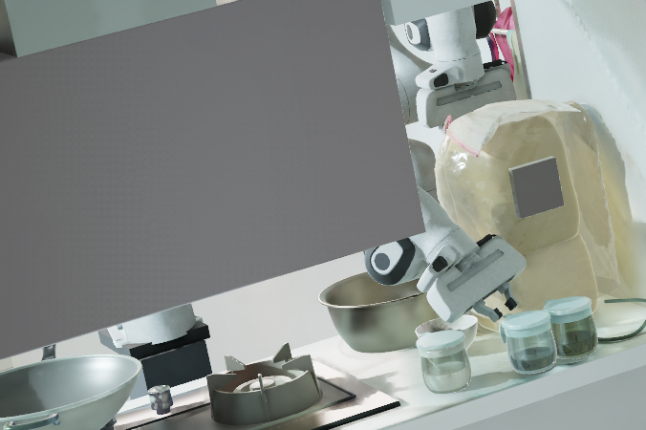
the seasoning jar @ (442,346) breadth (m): 0.08
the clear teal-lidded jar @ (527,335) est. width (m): 0.08
